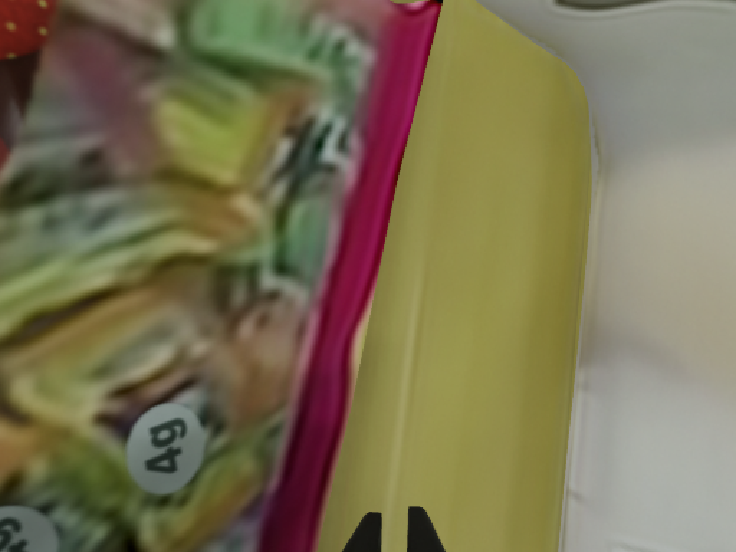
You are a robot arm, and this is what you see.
Query: Which sits closer to the camera, the spot at <308, 442> or the spot at <541, 266>, in this frame?
Result: The spot at <308, 442>.
Query: Which sits closer to the camera, the spot at <181, 325> or the spot at <319, 433>, in this frame?
Result: The spot at <181, 325>.
Query: Which sits closer to the camera, the spot at <388, 496> or the spot at <584, 155>, in this frame?
Result: The spot at <388, 496>.
